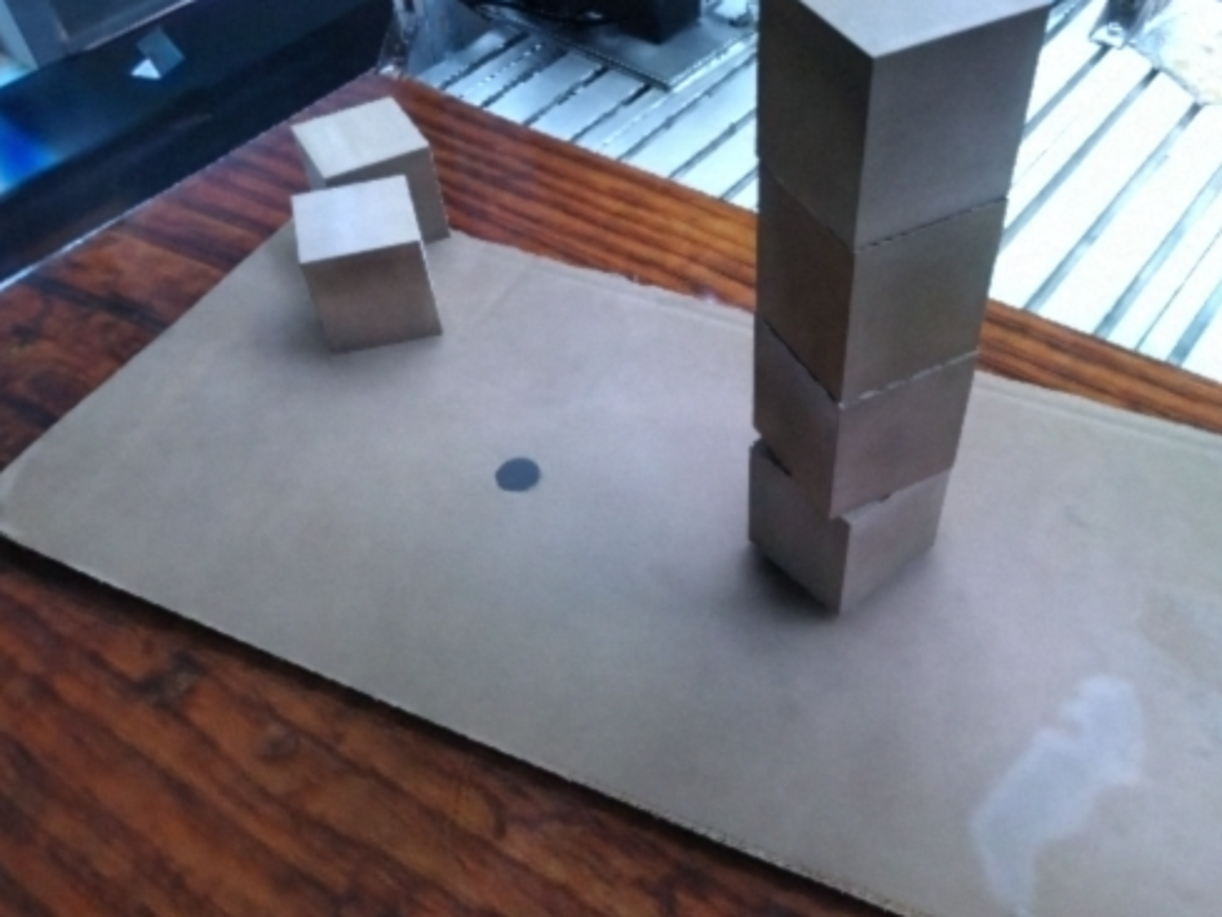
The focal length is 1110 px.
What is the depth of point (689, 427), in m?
0.549
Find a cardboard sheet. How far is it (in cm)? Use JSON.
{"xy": [1067, 605], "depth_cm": 47.6}
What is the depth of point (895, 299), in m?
0.358
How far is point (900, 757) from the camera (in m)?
0.434
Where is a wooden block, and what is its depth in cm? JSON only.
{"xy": [349, 276], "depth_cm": 55.4}
